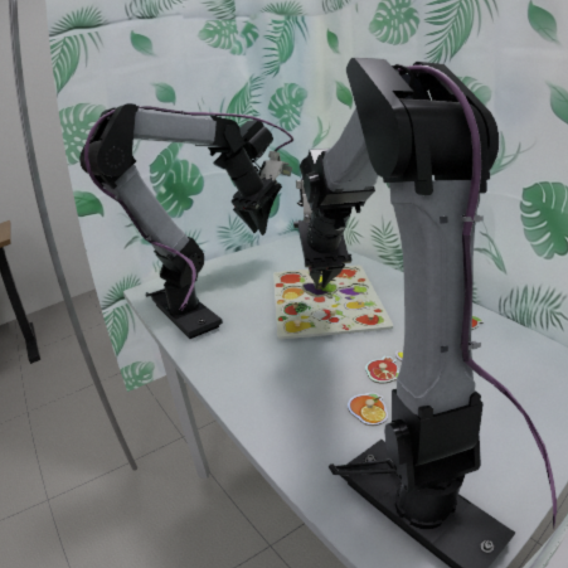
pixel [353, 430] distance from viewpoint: 52.7 centimeters.
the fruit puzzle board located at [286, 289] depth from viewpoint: 92.8 centimeters.
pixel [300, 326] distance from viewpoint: 76.7 centimeters.
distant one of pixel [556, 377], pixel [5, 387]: Pixel [5, 387].
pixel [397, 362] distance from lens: 65.8 centimeters.
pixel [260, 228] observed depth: 92.2 centimeters.
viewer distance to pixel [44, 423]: 155.7 centimeters.
